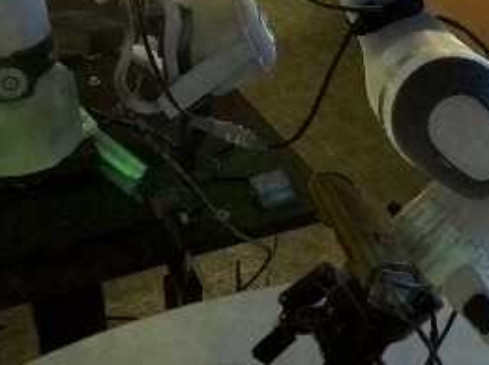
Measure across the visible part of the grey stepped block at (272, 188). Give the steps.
Actual size ≈ 4.5 cm
Edges: (253, 195), (289, 183)
Apparent size = √((289 - 253)² + (195 - 183)²) = 38 px
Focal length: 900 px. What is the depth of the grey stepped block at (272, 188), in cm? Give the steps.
Depth = focal length × actual size / apparent size = 900 × 4.5 / 38 = 106.6 cm
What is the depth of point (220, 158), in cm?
113.5
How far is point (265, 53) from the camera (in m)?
0.969
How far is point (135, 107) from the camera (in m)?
0.929
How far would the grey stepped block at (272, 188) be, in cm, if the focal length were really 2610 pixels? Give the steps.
Depth = focal length × actual size / apparent size = 2610 × 4.5 / 38 = 309.1 cm
